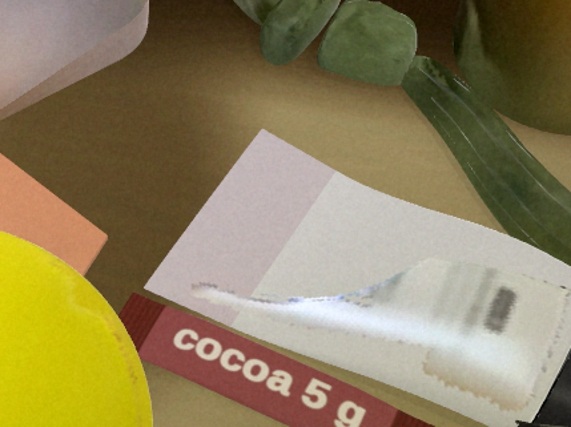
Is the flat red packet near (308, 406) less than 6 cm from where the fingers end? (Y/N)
N
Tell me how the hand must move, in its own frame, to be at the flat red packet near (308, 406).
right: 3.8 cm, down: 2.4 cm and forward: 11.2 cm
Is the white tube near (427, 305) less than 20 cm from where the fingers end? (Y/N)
Y
